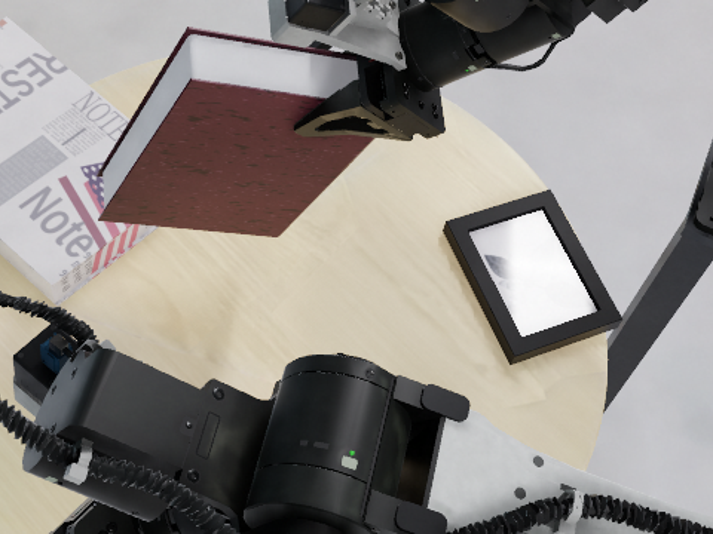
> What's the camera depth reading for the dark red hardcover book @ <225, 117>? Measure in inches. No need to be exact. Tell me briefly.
Close to 34 inches.
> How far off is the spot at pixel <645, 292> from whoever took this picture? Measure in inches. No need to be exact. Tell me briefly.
Looks like 57 inches.
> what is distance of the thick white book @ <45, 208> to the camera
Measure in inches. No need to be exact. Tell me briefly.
Approximately 43 inches.
